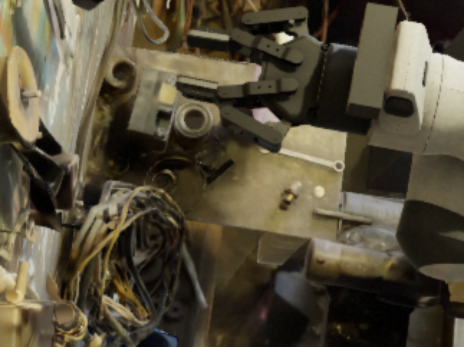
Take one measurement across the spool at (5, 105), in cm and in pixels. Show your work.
Actual size ≈ 6.3 cm
Endpoints: (1, 56), (9, 143)
Size in pixels = √((9 − 1)² + (143 − 56)²) = 87 px
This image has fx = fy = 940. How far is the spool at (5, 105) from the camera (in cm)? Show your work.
Distance = focal length × actual size / size in pixels = 940 × 6.3 / 87 = 68.1 cm
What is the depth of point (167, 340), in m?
2.06
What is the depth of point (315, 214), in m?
1.59
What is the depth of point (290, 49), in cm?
82.3
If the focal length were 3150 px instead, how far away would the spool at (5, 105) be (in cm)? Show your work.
Distance = focal length × actual size / size in pixels = 3150 × 6.3 / 87 = 228.1 cm
